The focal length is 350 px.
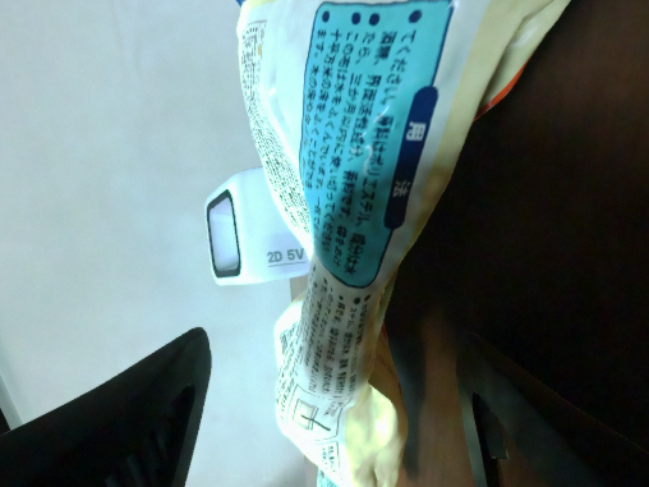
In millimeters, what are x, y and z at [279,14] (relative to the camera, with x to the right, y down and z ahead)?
(-12, -61, 94)

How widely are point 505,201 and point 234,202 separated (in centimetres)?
23.2

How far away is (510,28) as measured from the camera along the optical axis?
0.059 meters

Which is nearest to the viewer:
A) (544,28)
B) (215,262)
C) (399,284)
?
(544,28)

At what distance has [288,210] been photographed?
15.3cm

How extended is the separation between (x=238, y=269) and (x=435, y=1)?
25.5cm

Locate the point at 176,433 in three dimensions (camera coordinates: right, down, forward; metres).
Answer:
(-0.033, 0.043, 0.080)

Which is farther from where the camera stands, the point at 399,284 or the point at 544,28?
the point at 399,284

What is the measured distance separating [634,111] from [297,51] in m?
0.068

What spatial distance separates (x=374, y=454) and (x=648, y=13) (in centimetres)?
14.1

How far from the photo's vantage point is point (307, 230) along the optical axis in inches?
5.99

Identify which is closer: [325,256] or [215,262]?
[325,256]

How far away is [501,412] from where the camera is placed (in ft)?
0.215

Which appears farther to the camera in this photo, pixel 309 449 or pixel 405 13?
pixel 309 449

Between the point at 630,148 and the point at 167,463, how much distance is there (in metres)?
0.106

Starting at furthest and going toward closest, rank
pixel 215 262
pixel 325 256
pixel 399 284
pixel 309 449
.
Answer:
pixel 215 262
pixel 399 284
pixel 309 449
pixel 325 256

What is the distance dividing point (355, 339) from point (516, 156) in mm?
58

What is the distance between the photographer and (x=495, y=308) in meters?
0.091

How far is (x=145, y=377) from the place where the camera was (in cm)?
6.6

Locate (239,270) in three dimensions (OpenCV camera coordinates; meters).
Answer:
(-0.069, 0.022, 0.288)

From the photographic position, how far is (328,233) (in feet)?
0.271

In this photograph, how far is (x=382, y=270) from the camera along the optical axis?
0.264ft

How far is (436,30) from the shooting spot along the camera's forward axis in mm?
59
